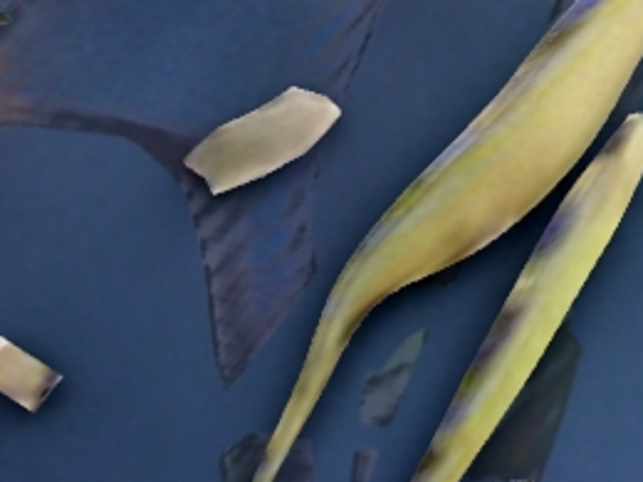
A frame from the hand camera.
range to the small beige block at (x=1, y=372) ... 22.3 centimetres
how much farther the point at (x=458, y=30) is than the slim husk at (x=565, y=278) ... 5.0 centimetres
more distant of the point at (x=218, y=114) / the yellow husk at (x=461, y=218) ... the point at (x=218, y=114)
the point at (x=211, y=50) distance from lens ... 27.4 centimetres
